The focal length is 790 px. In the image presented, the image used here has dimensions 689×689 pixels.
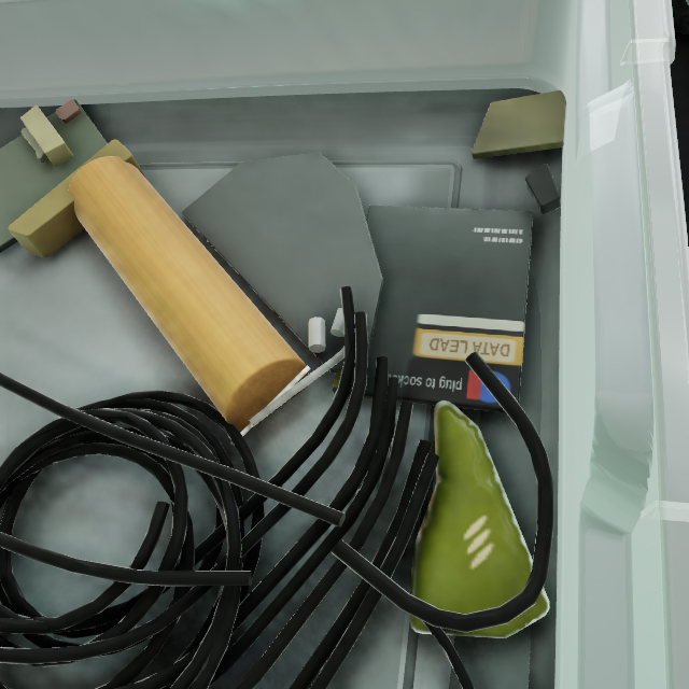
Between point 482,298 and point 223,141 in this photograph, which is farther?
point 223,141

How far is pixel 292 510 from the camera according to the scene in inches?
11.85

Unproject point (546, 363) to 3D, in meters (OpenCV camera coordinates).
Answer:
(0.080, 0.007, 0.314)

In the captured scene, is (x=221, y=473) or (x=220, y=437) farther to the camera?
(x=220, y=437)

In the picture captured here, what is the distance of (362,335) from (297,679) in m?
0.121

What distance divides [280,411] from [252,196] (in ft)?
0.377

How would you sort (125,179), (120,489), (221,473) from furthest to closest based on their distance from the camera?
(125,179), (120,489), (221,473)

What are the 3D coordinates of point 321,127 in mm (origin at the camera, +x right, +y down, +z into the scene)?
(-12, -111, 404)

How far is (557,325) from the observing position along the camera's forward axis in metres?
0.318

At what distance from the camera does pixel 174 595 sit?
0.271m

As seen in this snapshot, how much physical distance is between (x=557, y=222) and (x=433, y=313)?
71mm

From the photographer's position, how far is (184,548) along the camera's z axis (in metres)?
0.279

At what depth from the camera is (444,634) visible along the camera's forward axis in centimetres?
25.9

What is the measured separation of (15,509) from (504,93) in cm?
29.0

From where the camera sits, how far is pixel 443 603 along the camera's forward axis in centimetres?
26.5

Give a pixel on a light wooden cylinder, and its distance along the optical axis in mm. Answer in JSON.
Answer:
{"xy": [177, 263], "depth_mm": 335}

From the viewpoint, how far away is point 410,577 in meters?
0.280

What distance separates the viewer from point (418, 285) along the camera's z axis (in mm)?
335

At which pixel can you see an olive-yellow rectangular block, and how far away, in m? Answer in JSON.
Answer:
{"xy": [546, 116], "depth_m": 0.363}
